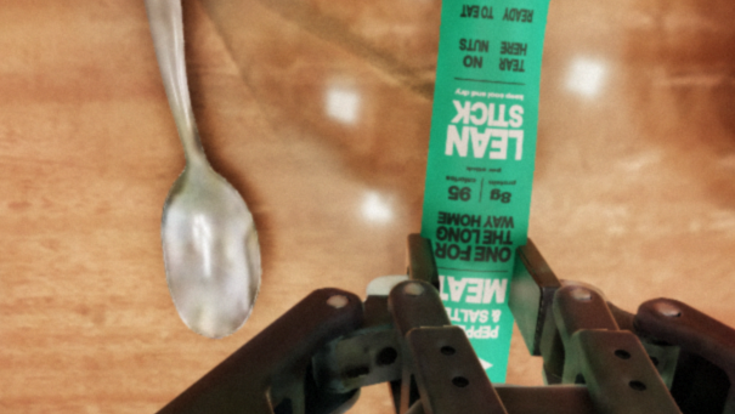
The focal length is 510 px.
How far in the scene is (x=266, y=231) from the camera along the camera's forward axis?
0.704 ft

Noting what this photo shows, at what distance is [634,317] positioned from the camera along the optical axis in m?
0.123

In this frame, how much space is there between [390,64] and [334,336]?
11.3cm

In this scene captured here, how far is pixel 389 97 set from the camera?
0.193m

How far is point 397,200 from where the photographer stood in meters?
0.207

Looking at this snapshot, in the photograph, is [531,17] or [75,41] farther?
[75,41]

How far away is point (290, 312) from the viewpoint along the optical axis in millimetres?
114

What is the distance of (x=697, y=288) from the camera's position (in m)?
0.212

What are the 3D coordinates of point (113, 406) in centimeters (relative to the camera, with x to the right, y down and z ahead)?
(-11.9, 9.3, 25.0)

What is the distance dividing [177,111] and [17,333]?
137 millimetres

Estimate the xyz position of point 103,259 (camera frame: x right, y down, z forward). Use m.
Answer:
(-0.111, 0.022, 0.224)

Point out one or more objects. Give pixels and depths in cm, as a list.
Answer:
- silver spoon (229, 254): 21.4 cm

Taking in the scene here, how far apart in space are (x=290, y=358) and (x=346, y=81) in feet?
0.394

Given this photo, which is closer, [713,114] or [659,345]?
[659,345]

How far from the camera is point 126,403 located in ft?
0.817

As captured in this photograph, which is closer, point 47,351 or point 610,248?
point 610,248

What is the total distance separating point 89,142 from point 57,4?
51 millimetres

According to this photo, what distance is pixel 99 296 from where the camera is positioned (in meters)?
0.230
